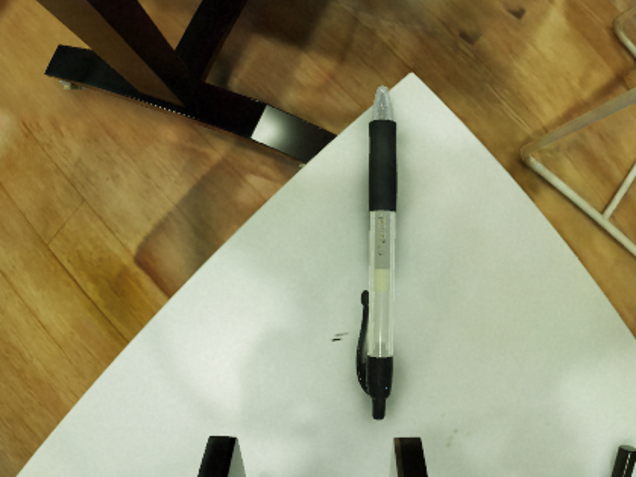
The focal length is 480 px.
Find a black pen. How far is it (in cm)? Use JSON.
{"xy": [384, 143], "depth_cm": 18.9}
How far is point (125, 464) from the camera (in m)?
0.21
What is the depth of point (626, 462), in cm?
20.4
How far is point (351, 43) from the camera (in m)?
0.90
